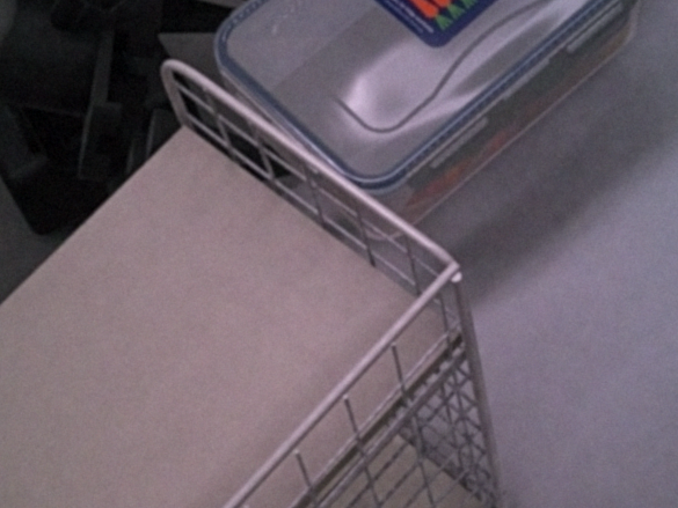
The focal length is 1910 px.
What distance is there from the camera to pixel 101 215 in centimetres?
75.6

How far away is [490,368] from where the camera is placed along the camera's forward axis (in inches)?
36.10

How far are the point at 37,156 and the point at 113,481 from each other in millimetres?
763

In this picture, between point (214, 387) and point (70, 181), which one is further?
point (70, 181)

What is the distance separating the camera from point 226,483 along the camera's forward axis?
693mm

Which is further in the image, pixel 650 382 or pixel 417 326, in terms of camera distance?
pixel 650 382

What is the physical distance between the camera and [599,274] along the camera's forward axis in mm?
933

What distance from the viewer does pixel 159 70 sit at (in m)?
1.46

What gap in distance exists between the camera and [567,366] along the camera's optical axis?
0.91 m

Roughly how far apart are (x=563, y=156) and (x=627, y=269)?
2.83 inches

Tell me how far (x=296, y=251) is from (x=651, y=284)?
0.836ft

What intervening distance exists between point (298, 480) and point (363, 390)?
4.2 centimetres

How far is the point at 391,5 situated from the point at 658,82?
163mm

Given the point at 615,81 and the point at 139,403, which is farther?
the point at 615,81

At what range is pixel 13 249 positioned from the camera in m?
1.50

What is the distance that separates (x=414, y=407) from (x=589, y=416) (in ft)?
0.69

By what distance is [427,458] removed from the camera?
0.89 m

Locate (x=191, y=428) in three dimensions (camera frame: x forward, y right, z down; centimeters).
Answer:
(70.6, -5.5, 6.5)

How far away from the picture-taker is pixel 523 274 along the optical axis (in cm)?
93.9

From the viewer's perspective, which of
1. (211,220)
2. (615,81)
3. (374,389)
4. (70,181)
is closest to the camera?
(374,389)

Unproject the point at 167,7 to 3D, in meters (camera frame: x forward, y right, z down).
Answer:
(0.968, -0.087, -0.125)

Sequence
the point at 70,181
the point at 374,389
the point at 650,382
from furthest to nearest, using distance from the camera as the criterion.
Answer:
the point at 70,181, the point at 650,382, the point at 374,389

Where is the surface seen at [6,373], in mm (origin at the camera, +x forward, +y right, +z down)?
(728, -128, 46)
